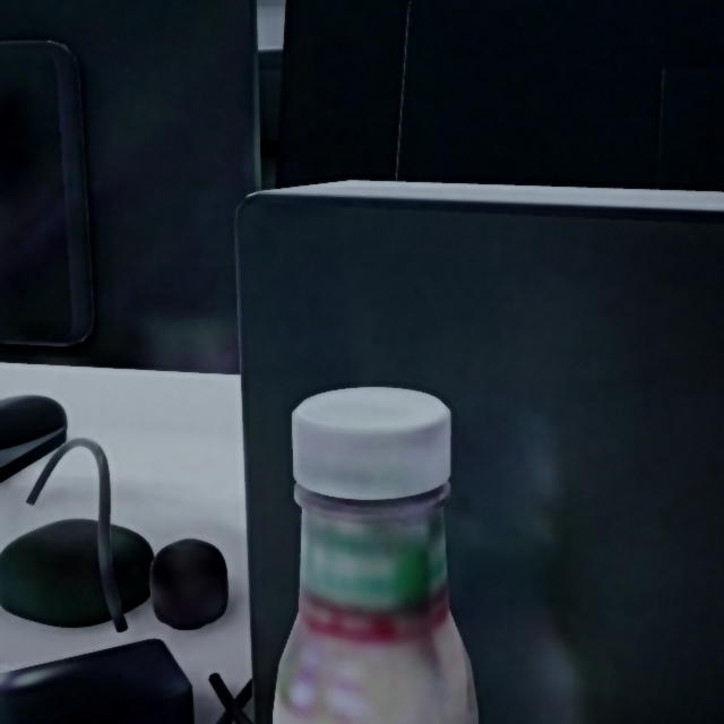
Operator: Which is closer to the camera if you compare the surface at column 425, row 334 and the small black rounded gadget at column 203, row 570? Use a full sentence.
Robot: Of the surface at column 425, row 334 and the small black rounded gadget at column 203, row 570, the camera is closer to the surface at column 425, row 334.
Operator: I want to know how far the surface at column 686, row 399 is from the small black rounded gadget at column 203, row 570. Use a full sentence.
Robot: The small black rounded gadget at column 203, row 570 lies at a distance from the surface at column 686, row 399 of about 12.4 inches.
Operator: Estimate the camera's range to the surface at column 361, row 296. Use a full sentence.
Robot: In this image, the depth of the surface at column 361, row 296 is roughly 15.2 inches.
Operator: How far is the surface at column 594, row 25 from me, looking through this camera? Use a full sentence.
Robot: Looking through the camera, the surface at column 594, row 25 is about 20.7 inches away.
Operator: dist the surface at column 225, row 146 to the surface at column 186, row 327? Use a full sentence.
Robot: The surface at column 186, row 327 lies at a distance from the surface at column 225, row 146 of about 5.4 inches.
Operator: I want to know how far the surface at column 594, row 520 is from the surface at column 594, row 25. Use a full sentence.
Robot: The distance of the surface at column 594, row 520 from the surface at column 594, row 25 is about 11.0 inches.
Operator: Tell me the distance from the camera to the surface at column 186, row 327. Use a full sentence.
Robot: The image puts the surface at column 186, row 327 at a depth of 31.3 inches.
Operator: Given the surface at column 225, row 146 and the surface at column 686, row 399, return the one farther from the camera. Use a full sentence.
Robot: Of the pair the surface at column 225, row 146 and the surface at column 686, row 399, the one farther out is the surface at column 225, row 146.
